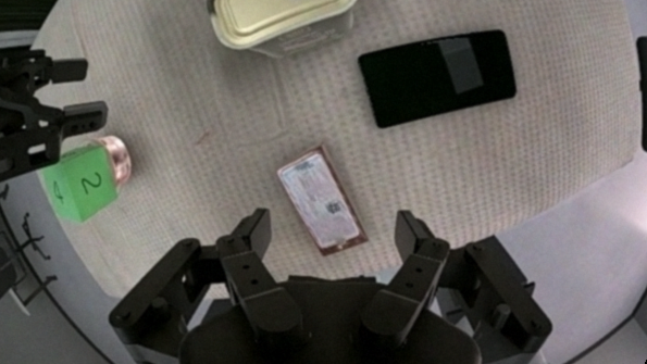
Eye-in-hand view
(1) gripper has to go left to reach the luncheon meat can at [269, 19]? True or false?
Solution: true
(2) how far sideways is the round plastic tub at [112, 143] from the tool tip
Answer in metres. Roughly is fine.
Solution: left by 0.29 m
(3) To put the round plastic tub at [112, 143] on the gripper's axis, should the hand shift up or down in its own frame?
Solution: up
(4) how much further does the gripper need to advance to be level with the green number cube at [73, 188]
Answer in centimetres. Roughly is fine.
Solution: about 2 cm
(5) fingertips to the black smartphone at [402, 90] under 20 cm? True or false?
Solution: true
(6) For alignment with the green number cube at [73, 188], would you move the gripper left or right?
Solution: left
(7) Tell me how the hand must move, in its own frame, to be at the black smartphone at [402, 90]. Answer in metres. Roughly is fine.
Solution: right by 0.06 m; up by 0.08 m; forward by 0.10 m
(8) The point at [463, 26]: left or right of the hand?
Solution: right
